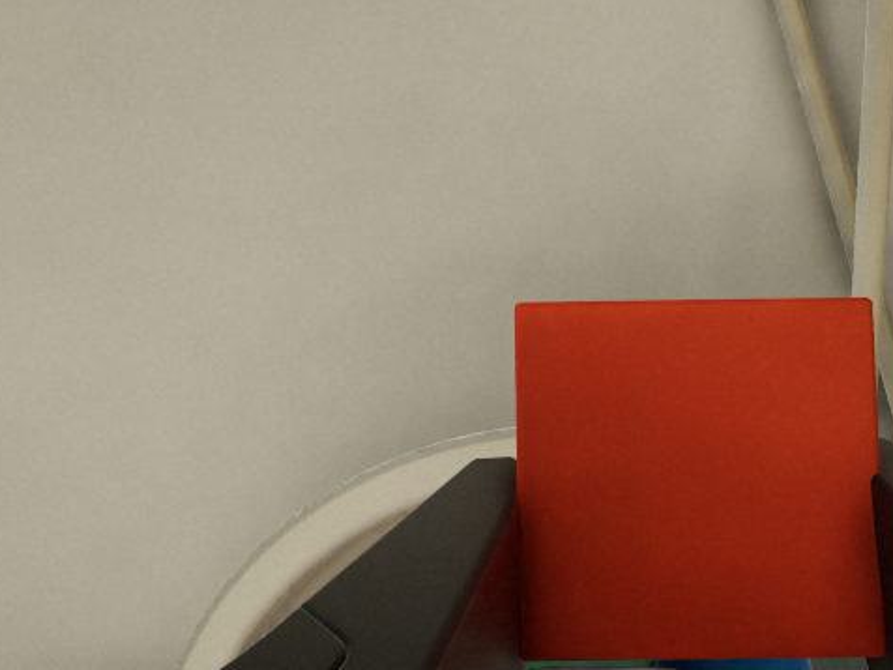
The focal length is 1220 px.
Query: Compared to 53 millimeters, is the red block @ (749, 410) wider? Return a boolean.
Result: false
Query: Which is closest to the camera between the red block @ (749, 410) and the wooden stick @ (802, 51)?
Result: That's the red block.
Query: Taking depth into account, what's the distance between the wooden stick @ (802, 51) and the red block @ (749, 410)?
Result: Roughly 143 millimeters in a straight line.
